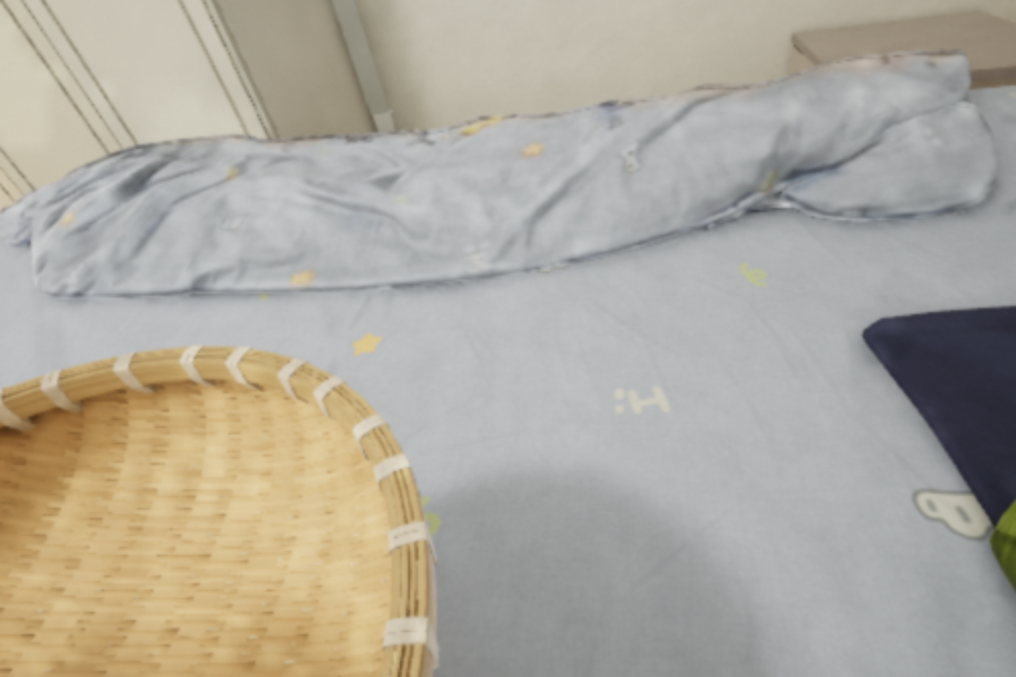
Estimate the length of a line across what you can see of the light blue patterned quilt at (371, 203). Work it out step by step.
Real size ≈ 138.4 cm
Edges: (32, 245), (991, 128)
Size in pixels = √((991 − 32)² + (245 − 128)²) = 966 px
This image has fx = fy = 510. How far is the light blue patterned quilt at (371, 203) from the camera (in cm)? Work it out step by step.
Depth = focal length × real size / size in pixels = 510 × 138.4 / 966 = 73.1 cm
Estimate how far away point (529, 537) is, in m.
0.375
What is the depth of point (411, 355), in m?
0.548
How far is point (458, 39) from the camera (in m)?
1.436
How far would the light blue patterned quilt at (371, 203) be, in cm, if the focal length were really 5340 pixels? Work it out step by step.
Depth = focal length × real size / size in pixels = 5340 × 138.4 / 966 = 765.1 cm
